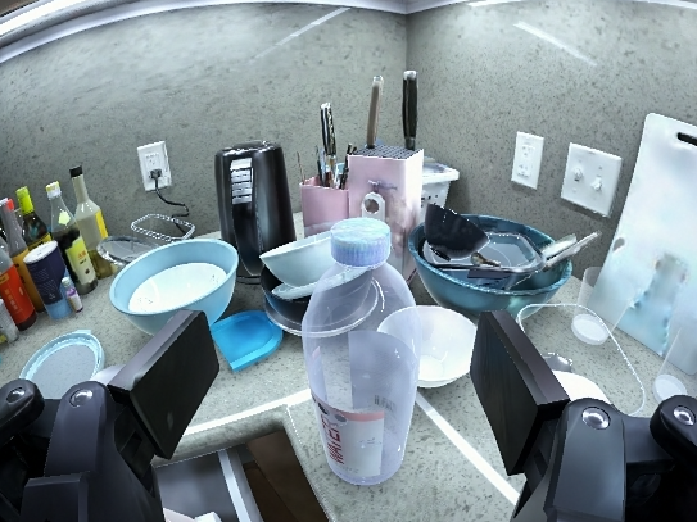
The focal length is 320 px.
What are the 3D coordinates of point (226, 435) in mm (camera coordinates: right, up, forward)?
(-144, -202, 320)

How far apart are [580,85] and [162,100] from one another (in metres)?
0.883

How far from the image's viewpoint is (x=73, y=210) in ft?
1.944

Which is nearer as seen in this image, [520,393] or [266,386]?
[520,393]

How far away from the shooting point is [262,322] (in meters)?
0.488

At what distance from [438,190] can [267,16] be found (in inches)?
24.59

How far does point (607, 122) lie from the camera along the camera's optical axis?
0.403 m

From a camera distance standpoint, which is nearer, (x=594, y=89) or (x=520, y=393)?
(x=520, y=393)

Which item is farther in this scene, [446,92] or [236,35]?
[446,92]

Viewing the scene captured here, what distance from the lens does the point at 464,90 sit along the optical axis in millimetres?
686

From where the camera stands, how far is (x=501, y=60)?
1.837 feet

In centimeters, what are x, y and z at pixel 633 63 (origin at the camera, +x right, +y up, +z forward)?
(47.1, 33.3, 31.3)

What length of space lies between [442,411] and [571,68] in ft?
2.054

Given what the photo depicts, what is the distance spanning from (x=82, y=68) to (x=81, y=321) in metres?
0.554

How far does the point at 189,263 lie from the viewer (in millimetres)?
549

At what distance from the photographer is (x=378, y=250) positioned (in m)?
0.164

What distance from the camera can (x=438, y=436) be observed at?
308 mm
